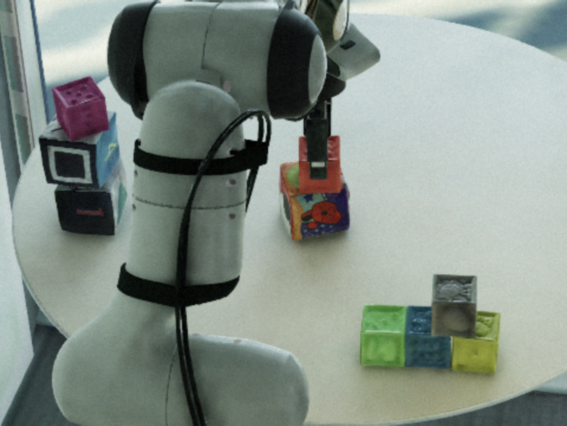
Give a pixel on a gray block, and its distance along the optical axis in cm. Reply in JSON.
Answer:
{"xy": [461, 314], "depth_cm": 227.7}

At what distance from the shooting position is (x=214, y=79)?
182.1 centimetres

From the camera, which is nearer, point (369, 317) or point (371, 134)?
point (369, 317)

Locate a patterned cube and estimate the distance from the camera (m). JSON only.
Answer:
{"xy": [63, 167], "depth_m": 2.504}

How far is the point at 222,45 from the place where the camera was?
182.9 cm

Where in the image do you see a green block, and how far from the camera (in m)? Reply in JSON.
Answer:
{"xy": [389, 327], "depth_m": 2.324}

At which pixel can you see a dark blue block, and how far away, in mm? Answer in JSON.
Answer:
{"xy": [418, 336], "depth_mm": 2314}

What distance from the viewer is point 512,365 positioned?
7.674ft

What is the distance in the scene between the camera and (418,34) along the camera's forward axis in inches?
115.38

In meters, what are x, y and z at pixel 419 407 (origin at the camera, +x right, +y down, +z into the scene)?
(0.165, 0.234, 2.286)

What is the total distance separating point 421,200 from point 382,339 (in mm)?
337

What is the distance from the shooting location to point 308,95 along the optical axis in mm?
1843

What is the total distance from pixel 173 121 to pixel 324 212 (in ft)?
2.512

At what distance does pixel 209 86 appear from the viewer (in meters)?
1.802

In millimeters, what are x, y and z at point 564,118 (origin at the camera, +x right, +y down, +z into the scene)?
(406, -136, 2743)

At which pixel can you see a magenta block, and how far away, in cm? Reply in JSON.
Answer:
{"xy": [82, 109], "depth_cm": 245.5}

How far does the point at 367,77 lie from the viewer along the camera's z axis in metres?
2.844

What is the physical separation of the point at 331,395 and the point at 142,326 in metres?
0.544

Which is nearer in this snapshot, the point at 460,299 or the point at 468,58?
the point at 460,299

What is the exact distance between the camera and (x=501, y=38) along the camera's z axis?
291.5 cm

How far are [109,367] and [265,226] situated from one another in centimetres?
76.8

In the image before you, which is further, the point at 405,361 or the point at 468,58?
the point at 468,58

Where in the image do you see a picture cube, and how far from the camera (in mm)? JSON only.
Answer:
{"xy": [300, 218], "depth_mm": 2515}
